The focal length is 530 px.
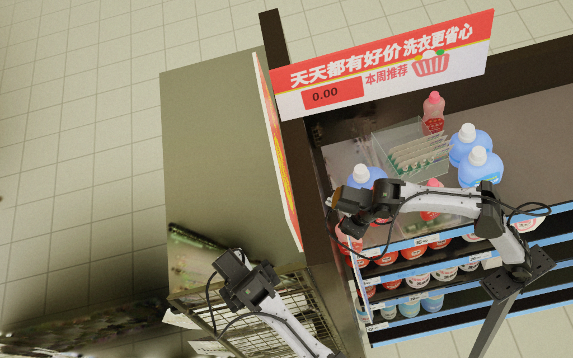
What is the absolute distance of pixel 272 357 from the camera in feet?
7.679

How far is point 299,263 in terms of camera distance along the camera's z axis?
4.864 ft

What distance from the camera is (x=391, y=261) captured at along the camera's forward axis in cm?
187.7

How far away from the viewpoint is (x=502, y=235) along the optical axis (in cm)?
126.5

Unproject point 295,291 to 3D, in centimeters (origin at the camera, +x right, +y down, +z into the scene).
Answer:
(2.7, 34.7, 161.9)

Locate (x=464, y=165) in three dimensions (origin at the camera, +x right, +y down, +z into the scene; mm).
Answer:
(541, -42, 1602)

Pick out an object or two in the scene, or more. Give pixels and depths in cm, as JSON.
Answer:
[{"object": "card packs", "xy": [431, 156], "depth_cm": 161.9}]

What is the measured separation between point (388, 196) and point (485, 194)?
236 mm

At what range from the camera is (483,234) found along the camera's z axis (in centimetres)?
124.3

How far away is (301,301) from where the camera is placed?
179.0 cm

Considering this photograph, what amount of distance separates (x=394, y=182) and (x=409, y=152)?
43.6 cm

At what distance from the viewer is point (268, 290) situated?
3.554ft

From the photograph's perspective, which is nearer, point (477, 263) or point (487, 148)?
point (487, 148)

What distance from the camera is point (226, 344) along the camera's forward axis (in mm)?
1976

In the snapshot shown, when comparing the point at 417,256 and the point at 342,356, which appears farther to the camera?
the point at 417,256

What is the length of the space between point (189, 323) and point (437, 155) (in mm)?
1020

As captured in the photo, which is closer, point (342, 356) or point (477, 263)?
point (342, 356)

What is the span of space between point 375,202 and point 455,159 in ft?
1.929
